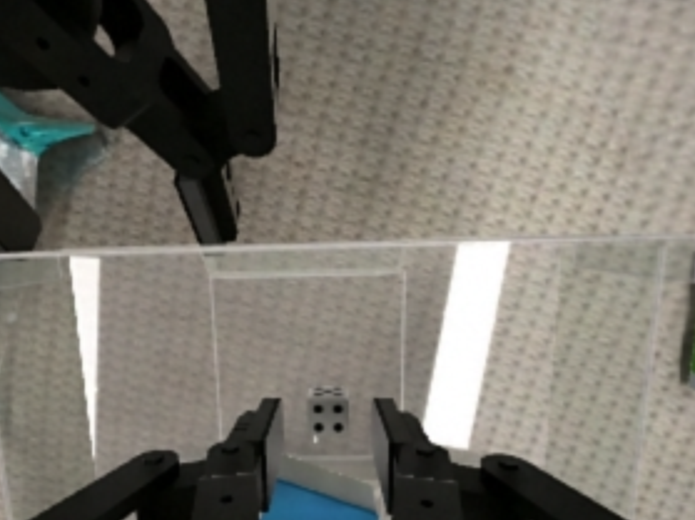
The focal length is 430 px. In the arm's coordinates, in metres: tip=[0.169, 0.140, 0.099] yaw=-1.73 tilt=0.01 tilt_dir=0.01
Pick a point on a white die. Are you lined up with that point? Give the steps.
White die: at (320, 409)
Where the gripper would land: (327, 416)
Error right in the picture ≈ -0.003 m
Error up in the picture ≈ 0.004 m
Picture right, in the arm's axes = (cos(yaw), sin(yaw)) = (cos(-1.73), sin(-1.73)) = (-0.159, -0.987)
Picture up, in the arm's axes = (-sin(yaw), cos(yaw)) = (0.987, -0.159)
Move = error right × picture right + error up × picture up = -0.003 × (-0.159, -0.987) + 0.004 × (0.987, -0.159) = (0.004, 0.002) m
Target = tip + move = (0.169, 0.140) + (0.004, 0.002) = (0.173, 0.142) m
Distance to move = √(0.004² + 0.002²) = 0.004 m
Lined up (within 0.02 m)? 0.004 < 0.02, so yes
